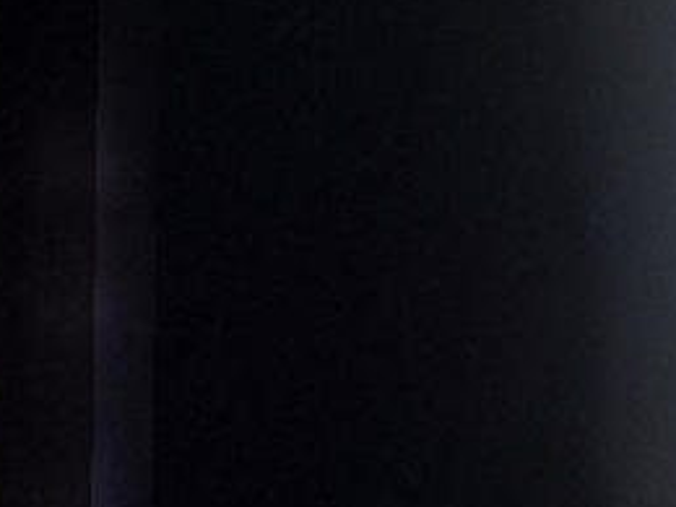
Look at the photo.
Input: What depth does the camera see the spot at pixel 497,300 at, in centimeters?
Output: Approx. 7.3 cm.
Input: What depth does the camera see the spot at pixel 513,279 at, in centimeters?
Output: Approx. 7.5 cm.
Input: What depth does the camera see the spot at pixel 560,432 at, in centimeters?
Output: Approx. 8.2 cm.
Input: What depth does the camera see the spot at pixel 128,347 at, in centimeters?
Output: Approx. 4.5 cm.
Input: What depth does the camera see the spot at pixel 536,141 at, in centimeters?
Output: Approx. 7.8 cm.
